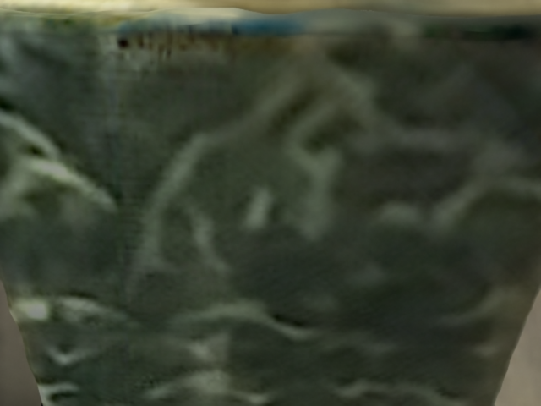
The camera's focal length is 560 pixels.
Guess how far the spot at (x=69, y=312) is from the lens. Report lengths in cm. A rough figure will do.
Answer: 8
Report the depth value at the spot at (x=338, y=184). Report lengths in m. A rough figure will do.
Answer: 0.07
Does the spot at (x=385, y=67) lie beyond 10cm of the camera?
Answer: No
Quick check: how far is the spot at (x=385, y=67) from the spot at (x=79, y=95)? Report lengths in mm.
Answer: 34
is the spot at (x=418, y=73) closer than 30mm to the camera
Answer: No
